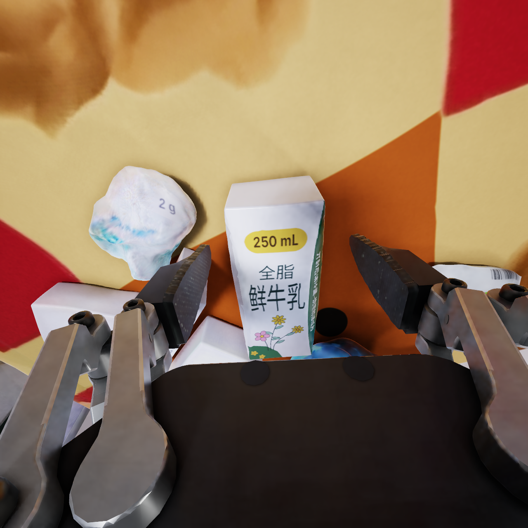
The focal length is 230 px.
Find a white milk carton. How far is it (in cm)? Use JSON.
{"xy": [269, 265], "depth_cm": 13.0}
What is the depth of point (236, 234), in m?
0.120
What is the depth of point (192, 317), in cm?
9.1
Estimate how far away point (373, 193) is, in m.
0.149
